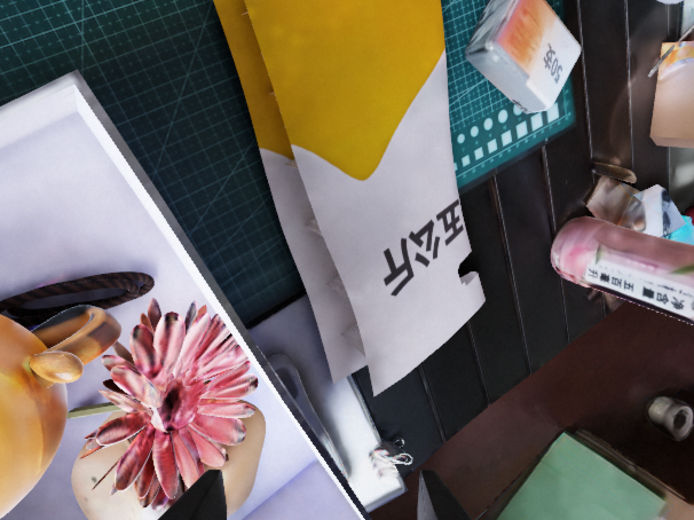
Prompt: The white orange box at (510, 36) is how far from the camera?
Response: ~31.9 centimeters

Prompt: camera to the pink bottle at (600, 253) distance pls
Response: ~40.9 centimeters

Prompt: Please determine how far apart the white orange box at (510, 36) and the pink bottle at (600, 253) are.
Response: ~19.9 centimeters

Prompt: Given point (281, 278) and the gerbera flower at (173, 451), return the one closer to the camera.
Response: the gerbera flower at (173, 451)

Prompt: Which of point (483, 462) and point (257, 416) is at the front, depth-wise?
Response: point (257, 416)

